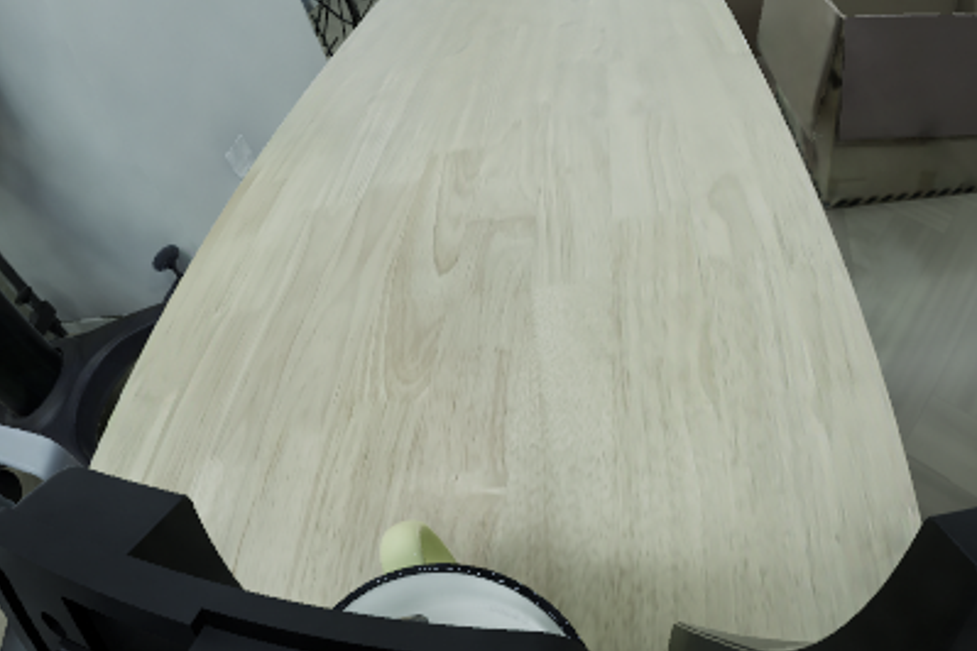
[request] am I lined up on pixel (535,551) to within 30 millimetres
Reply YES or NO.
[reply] NO
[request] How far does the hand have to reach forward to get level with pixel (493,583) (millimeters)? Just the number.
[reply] 19
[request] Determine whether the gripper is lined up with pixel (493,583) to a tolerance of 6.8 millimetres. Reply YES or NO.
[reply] NO
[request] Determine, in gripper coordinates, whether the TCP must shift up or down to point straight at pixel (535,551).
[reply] down
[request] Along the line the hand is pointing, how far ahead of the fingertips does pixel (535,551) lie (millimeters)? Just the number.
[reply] 94
